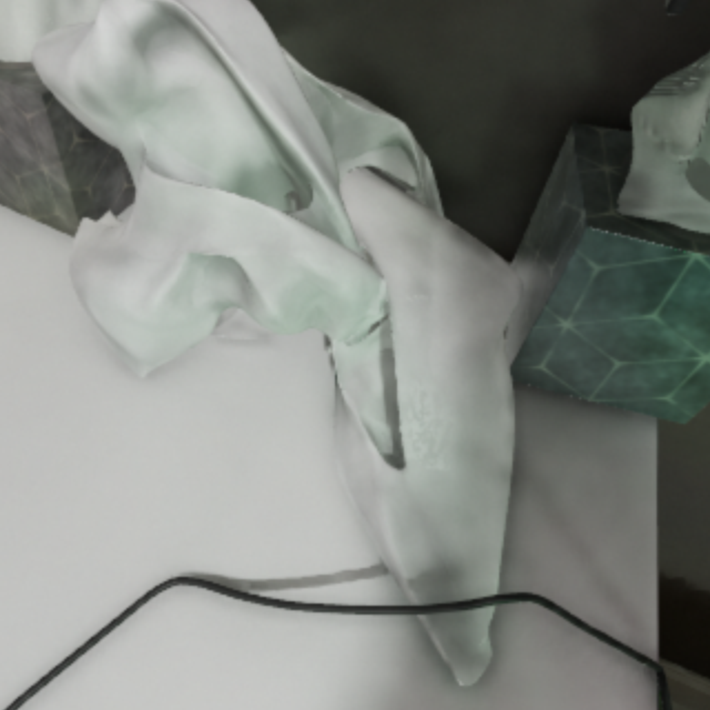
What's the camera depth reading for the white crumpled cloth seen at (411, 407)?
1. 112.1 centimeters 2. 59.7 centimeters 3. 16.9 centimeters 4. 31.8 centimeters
4.

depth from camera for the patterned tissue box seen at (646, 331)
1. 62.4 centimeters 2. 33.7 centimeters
2.

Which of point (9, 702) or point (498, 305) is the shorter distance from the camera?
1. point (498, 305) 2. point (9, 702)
2.

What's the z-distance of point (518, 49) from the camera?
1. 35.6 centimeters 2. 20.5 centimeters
1.

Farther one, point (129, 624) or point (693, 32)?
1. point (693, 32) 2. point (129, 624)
1.

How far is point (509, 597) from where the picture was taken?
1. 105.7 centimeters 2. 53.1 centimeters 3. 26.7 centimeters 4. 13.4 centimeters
3.

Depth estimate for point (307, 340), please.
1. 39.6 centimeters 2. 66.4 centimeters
1.

